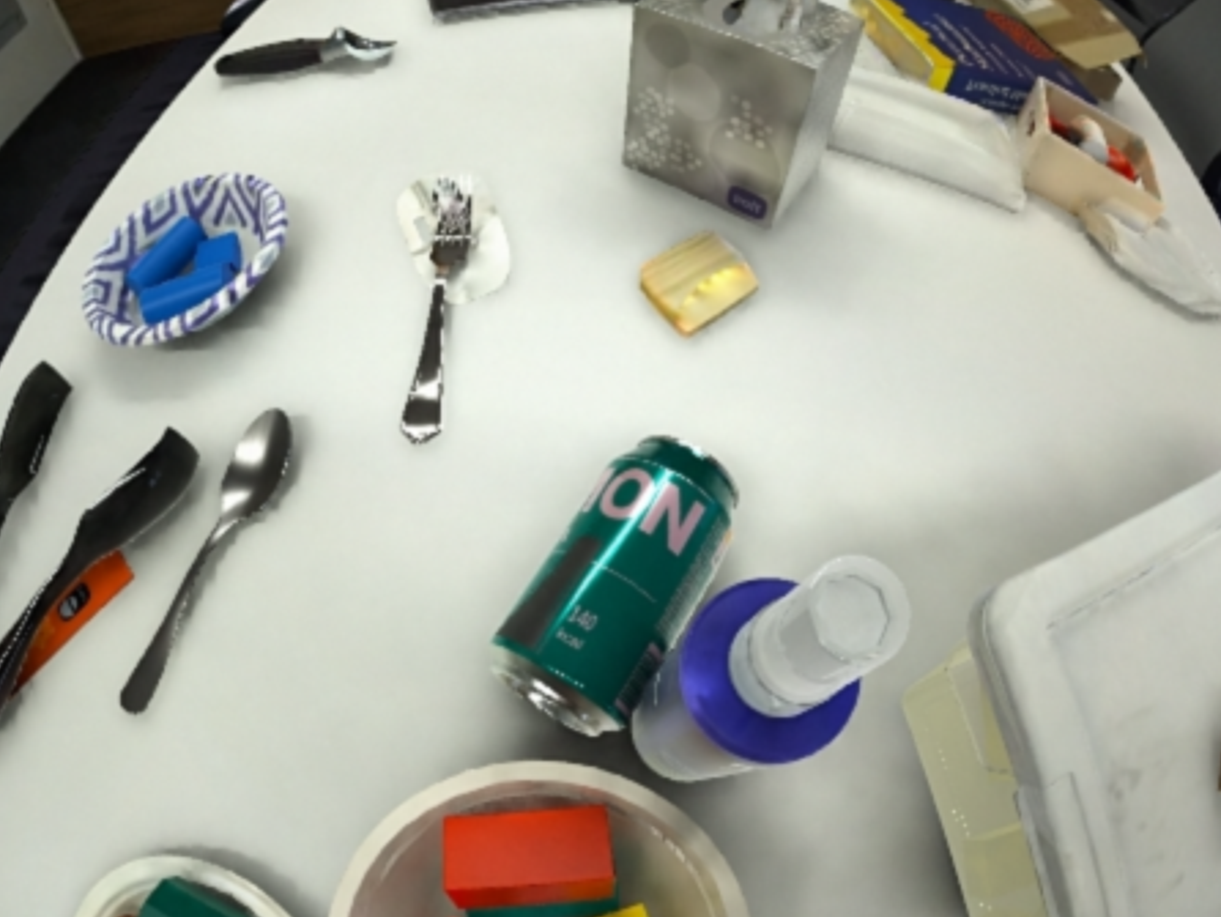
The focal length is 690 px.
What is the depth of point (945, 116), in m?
0.47
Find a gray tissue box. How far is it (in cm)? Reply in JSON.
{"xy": [724, 124], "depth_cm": 36.8}
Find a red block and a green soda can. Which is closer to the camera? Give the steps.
Red block: at (477, 877), depth ~ 21.5 cm
Green soda can: at (611, 620), depth ~ 25.1 cm
Depths: 21.5 < 25.1
Closer: red block
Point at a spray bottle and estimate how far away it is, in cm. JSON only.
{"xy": [707, 710], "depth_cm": 16.5}
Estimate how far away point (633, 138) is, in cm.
41.8
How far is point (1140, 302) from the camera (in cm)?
41.5
